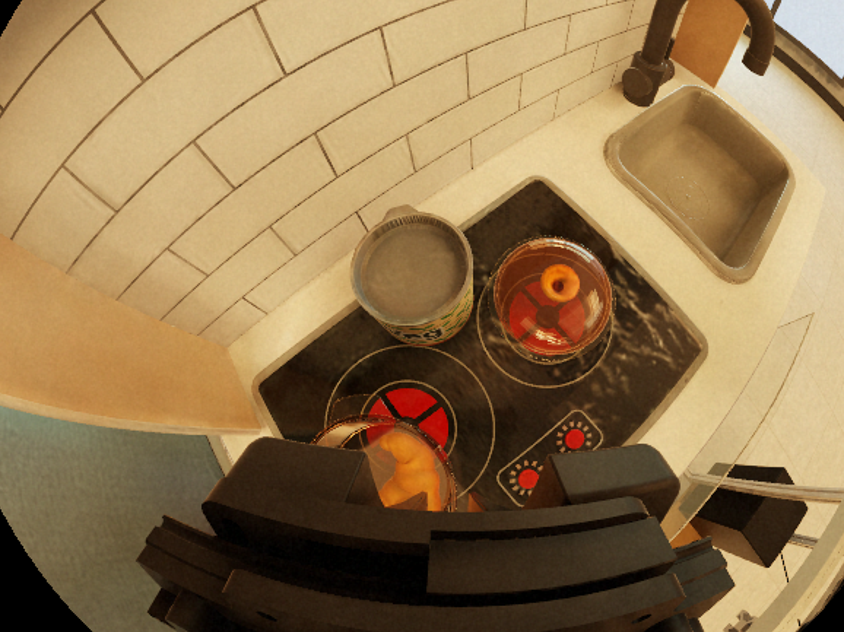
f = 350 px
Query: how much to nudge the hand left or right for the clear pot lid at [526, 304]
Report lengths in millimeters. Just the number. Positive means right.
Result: 46
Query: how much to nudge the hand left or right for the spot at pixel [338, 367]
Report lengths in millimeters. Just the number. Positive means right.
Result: -74
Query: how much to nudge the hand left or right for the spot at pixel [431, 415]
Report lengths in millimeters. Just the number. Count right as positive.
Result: -11
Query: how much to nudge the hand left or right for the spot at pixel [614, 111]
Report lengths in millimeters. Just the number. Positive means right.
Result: 163
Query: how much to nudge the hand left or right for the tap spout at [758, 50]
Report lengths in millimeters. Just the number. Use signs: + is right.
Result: 259
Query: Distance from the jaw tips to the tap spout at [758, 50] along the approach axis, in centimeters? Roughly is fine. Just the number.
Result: 10
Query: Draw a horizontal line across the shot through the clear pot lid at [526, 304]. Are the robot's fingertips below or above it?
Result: below
